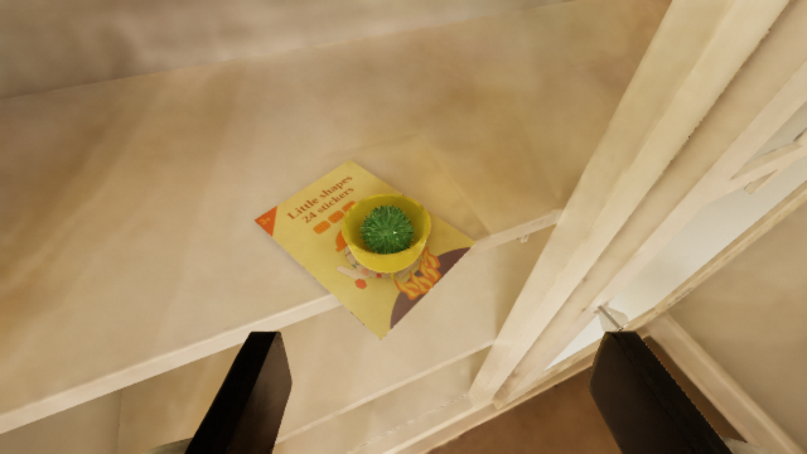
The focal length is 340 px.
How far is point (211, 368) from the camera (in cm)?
48.2
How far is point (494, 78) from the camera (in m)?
0.44
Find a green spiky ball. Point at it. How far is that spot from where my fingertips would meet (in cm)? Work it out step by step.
Where the fingertips would meet: pixel (436, 326), depth ≈ 10.1 cm
Green spiky ball: pixel (377, 228), depth ≈ 23.6 cm
Ahead = object depth − fingertip depth = 23.6 − 10.1 = 13.5 cm
Right of the fingertips ≈ -2.8 cm
Down from the fingertips ≈ -2.8 cm
Distance = √(ahead² + right² + down²) = √(13.5² + (-2.8)² + (-2.8)²) = 14.1 cm
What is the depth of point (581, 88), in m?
0.42
